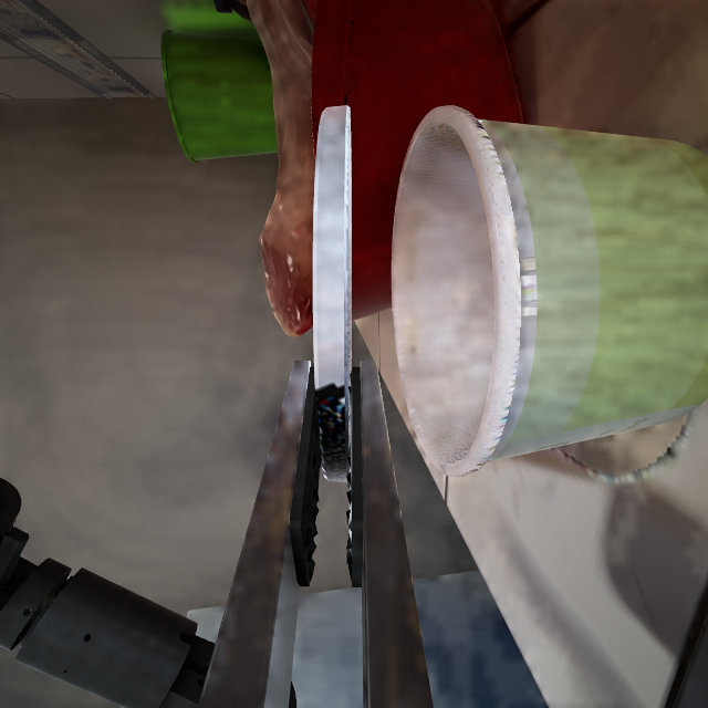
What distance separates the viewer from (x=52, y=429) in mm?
1415

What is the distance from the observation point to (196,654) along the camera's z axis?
1.268 ft

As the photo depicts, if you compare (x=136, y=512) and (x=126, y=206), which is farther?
(x=136, y=512)

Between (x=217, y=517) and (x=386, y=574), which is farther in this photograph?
(x=217, y=517)

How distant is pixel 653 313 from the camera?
10.2 cm

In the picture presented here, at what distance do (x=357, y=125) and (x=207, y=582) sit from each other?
6.364ft

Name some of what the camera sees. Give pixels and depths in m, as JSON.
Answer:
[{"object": "white tub lid", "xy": [330, 238], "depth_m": 0.091}]

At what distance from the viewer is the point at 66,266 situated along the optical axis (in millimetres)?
1255

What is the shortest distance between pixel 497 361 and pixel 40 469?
5.970 ft

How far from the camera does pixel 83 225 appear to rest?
1.23m

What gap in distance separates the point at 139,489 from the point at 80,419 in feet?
1.09

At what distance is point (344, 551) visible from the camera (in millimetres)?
1739

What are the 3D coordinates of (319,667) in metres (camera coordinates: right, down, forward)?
(-0.123, 1.111, 1.464)

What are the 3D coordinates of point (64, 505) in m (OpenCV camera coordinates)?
(-1.058, 0.552, 1.512)

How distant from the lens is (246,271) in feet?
4.34

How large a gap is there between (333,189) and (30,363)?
162.1 centimetres

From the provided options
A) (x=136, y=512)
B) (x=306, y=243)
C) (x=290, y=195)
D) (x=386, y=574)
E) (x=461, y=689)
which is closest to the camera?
(x=386, y=574)

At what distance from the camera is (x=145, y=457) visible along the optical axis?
58.65 inches
